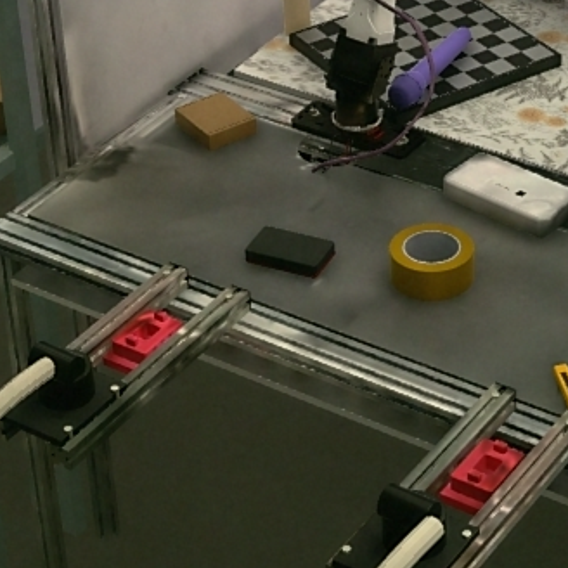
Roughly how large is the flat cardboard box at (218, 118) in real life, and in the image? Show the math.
True span ≈ 9.3 cm
Edges: (187, 131), (245, 109)
Apparent span = √((245 − 187)² + (131 − 109)²) = 62 px
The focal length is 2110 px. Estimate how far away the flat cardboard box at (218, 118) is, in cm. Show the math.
Distance from the camera = focal length × true span ÷ apparent span = 2110 × 9.3 ÷ 62 = 316.5 cm
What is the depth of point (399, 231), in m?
2.905
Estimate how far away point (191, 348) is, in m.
2.671
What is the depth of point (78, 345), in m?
2.676
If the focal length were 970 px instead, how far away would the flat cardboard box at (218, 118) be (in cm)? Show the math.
Distance from the camera = focal length × true span ÷ apparent span = 970 × 9.3 ÷ 62 = 145.5 cm
